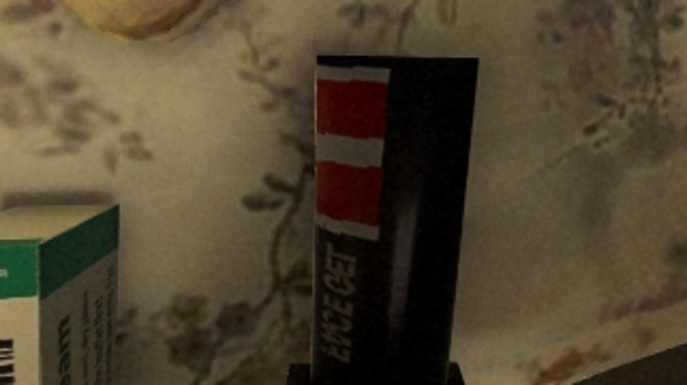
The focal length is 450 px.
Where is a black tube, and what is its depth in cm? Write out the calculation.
Pixel: (401, 279)
Edge pixels: (312, 307), (453, 309)
Size in pixels = √((453 − 312)² + (309 − 307)²) = 141 px
Actual size ≈ 3.2 cm
Distance from the camera = focal length × actual size / size in pixels = 450 × 3.2 / 141 = 10.2 cm
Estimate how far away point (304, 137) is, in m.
0.133
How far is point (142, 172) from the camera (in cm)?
12.3
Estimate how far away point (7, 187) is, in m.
0.115
